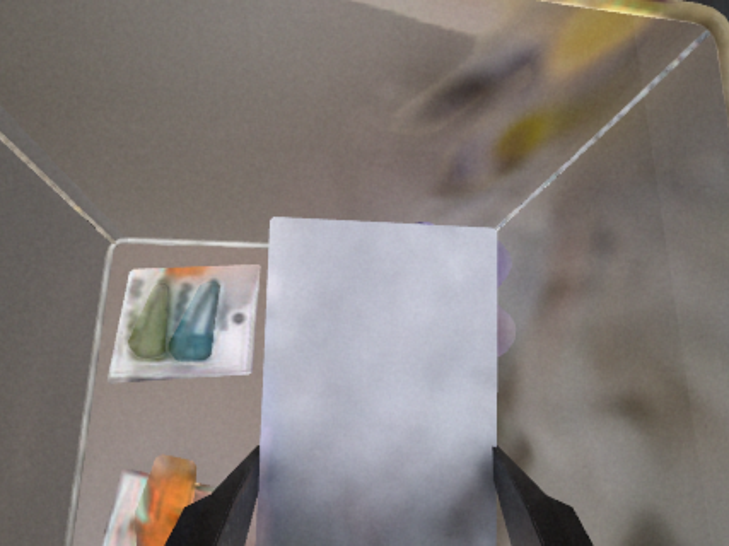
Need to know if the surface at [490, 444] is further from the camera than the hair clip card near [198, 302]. No.
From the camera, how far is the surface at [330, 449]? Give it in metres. 0.141 m.
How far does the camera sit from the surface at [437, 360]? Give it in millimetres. 145 mm.
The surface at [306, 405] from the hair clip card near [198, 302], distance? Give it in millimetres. 127 mm.
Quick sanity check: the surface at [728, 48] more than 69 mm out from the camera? Yes.
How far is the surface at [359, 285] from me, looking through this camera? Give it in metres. 0.147 m.
